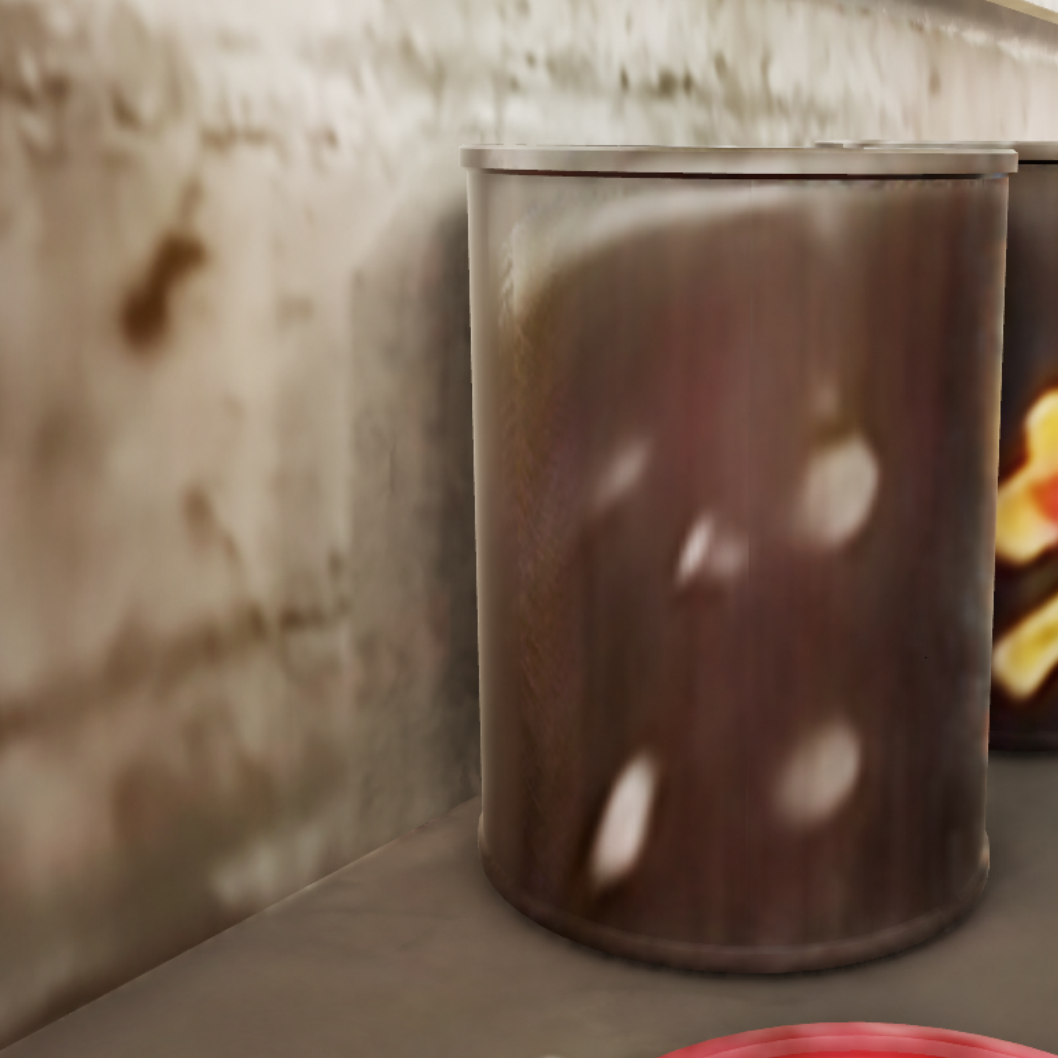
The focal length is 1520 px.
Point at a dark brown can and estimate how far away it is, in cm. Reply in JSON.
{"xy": [746, 613], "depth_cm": 25.2}
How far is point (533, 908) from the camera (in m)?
0.278
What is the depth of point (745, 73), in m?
0.414
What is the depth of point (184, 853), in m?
0.269
